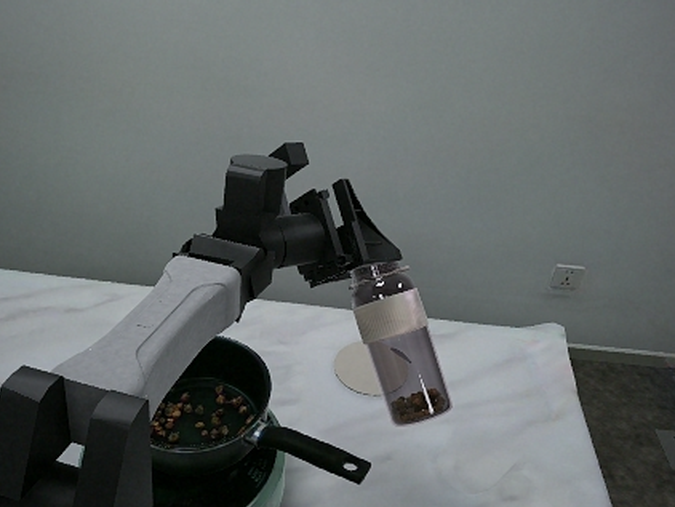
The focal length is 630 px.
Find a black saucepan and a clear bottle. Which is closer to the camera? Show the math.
Black saucepan: pixel (245, 378), depth ≈ 88.6 cm
Clear bottle: pixel (402, 362), depth ≈ 71.9 cm
Compare the depths: 71.9 < 88.6
Answer: clear bottle
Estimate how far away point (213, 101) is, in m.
1.742
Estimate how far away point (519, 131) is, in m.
1.736
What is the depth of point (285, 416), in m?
0.973
